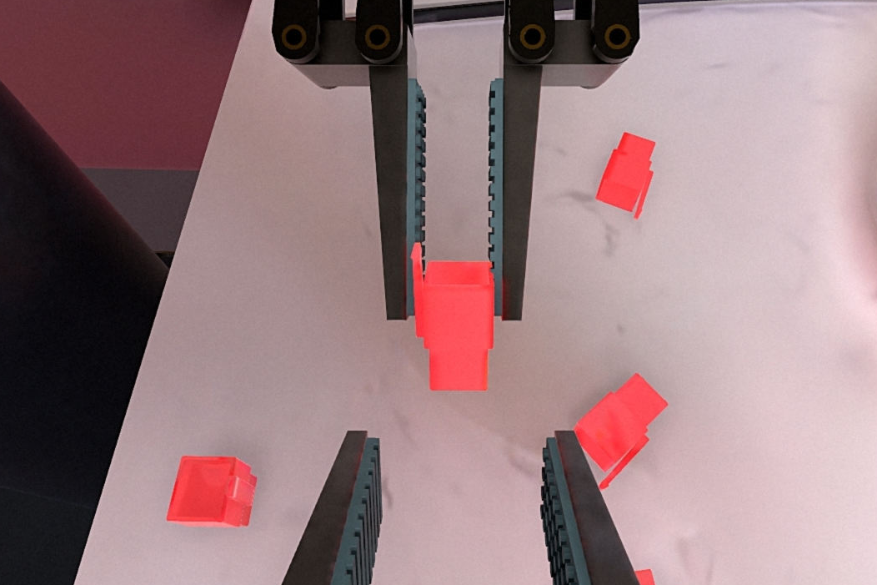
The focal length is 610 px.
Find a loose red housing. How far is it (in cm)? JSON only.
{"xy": [633, 168], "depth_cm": 25.9}
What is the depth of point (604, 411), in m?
0.205
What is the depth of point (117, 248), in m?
0.315
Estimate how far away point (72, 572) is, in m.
0.600
